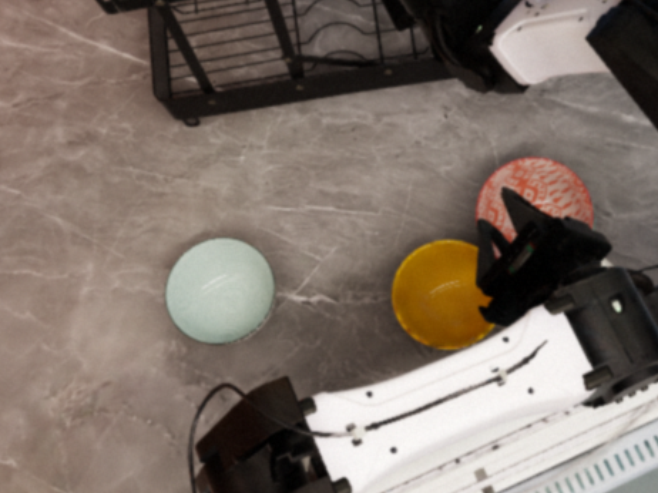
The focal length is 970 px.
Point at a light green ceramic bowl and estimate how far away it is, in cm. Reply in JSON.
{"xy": [218, 285], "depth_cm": 102.6}
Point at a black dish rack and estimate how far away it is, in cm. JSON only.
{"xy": [158, 19], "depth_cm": 108.3}
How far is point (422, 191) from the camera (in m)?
1.051
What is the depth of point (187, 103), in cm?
103.2
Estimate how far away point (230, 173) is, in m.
1.074
